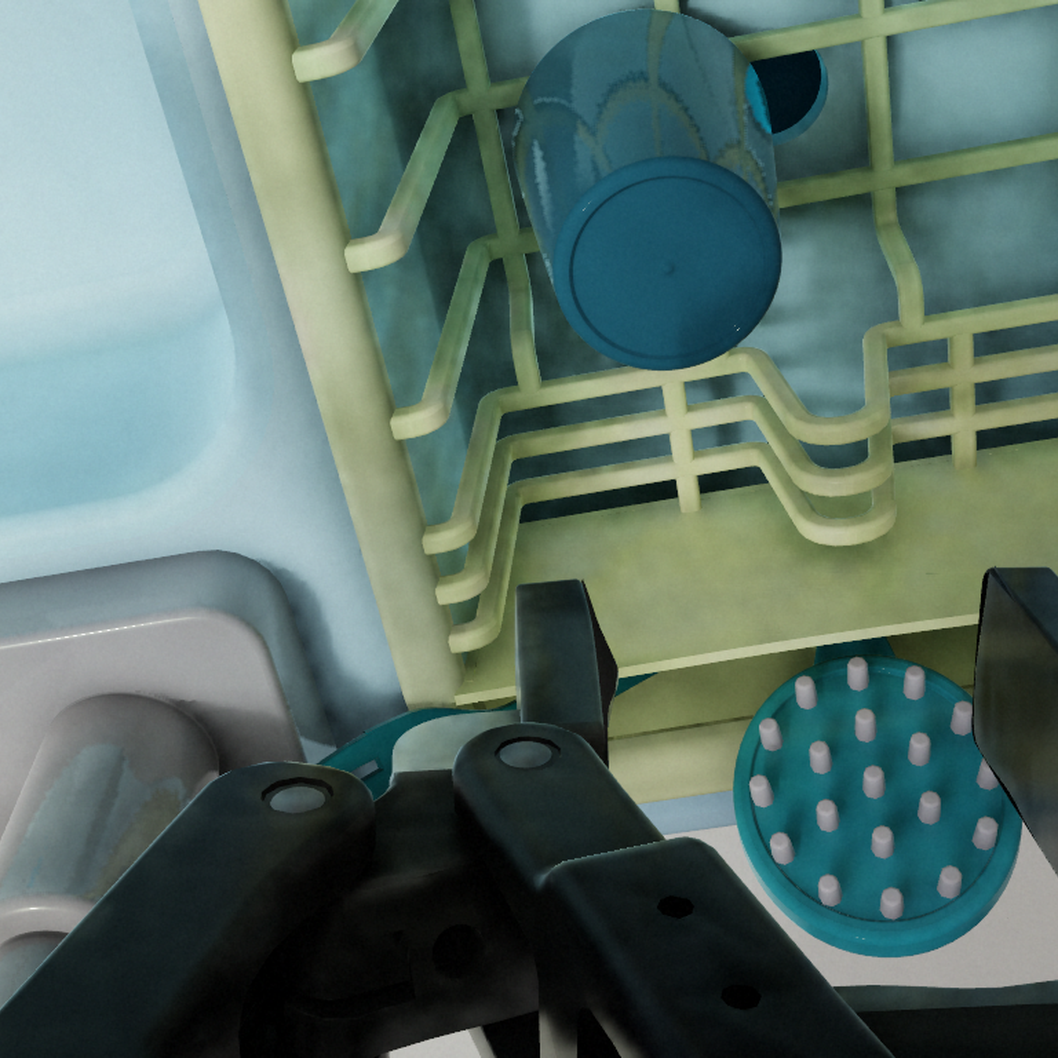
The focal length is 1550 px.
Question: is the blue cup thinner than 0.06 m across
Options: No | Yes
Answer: Yes

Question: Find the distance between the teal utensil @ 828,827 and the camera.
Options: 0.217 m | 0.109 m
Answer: 0.217 m

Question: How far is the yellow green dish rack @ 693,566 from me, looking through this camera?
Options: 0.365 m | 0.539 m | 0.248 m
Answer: 0.248 m

